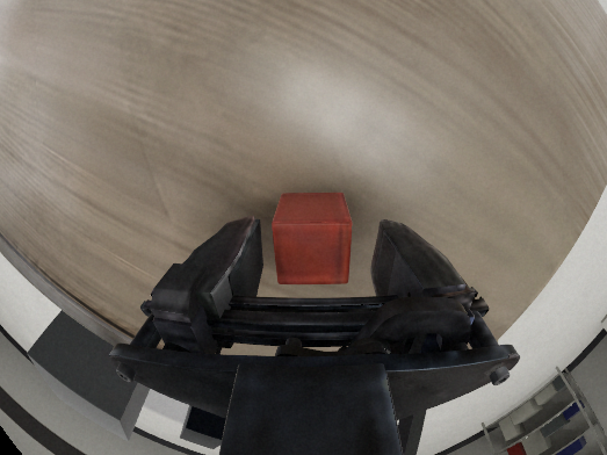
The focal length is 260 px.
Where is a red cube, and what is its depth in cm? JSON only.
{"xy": [312, 216], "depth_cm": 9.6}
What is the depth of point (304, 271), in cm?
10.1
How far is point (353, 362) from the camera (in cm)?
4.3
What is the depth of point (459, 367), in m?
0.04
